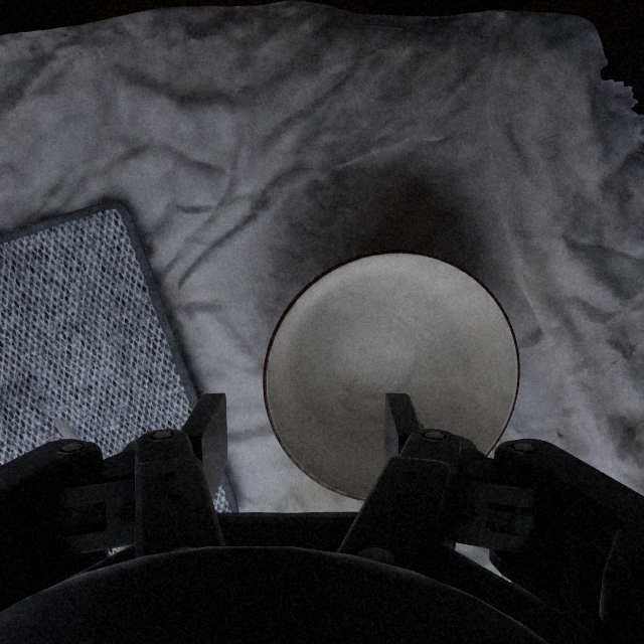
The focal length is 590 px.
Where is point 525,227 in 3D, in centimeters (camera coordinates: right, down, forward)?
(10.4, -4.8, 30.2)

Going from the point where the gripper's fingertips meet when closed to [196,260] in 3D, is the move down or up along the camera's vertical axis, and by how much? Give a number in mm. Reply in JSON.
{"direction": "up", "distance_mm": 61}

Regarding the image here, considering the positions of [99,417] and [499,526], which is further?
[99,417]

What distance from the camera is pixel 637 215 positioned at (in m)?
0.30

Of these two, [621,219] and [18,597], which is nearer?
[18,597]

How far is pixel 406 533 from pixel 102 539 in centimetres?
7.4

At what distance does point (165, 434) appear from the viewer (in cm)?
13.1

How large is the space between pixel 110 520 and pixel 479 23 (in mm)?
281

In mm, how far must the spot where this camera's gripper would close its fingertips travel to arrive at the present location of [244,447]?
141

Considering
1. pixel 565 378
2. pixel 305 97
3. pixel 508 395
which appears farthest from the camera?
pixel 565 378

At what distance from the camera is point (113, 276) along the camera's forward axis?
28.7cm

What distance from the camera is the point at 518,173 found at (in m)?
0.30

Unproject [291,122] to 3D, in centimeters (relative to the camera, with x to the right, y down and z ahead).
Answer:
(-1.5, -9.6, 28.6)

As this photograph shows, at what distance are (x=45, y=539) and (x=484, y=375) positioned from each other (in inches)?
7.85

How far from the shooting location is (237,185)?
28.8 cm

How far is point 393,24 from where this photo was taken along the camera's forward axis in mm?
289

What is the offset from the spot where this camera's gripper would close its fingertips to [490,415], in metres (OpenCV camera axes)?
(0.081, 0.012, 0.087)

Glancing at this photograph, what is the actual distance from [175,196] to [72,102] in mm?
62

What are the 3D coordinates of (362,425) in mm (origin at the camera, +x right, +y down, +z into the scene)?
(20, 51, 296)

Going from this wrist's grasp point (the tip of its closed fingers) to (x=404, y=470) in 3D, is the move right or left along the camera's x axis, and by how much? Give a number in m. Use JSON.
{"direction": "right", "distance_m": 0.019}

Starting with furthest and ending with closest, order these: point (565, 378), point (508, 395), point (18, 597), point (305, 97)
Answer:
1. point (565, 378)
2. point (305, 97)
3. point (508, 395)
4. point (18, 597)

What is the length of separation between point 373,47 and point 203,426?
0.21 meters

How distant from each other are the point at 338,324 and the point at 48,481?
0.624ft

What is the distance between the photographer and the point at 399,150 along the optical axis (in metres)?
0.29

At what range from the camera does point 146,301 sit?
11.39 inches

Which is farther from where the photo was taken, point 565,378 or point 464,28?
point 565,378

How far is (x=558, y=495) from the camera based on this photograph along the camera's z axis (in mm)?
109
